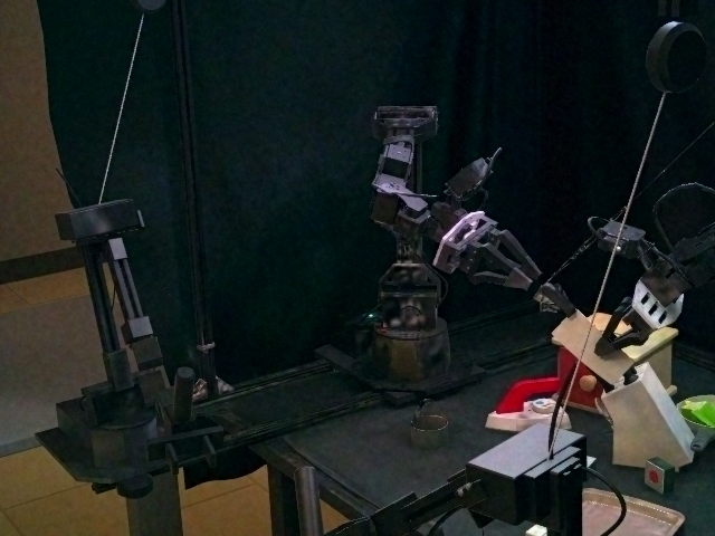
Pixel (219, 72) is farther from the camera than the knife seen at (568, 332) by 0.3 m.
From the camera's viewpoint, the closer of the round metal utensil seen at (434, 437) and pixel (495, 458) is pixel (495, 458).
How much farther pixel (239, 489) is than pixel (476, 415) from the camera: 1.4 m.
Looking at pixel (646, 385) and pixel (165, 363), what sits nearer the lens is pixel (646, 385).
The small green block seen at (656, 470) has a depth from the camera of 1.6 m.
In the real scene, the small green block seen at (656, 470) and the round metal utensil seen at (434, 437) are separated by 0.3 m, point to point.
